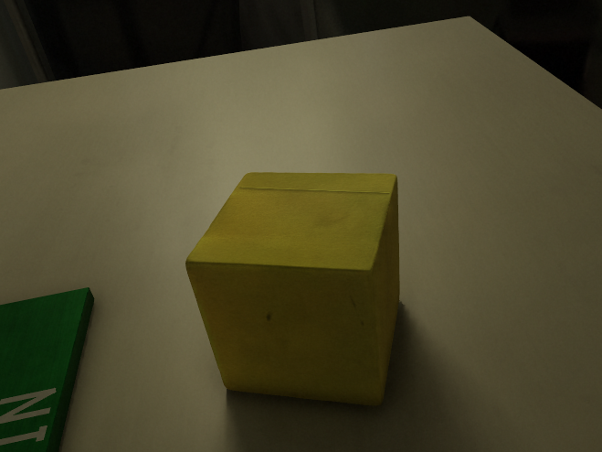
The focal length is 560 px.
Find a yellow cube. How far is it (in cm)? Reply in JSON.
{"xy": [263, 282], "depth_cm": 17.3}
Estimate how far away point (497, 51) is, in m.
0.477
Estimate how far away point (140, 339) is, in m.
0.240
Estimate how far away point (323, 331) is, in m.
0.179
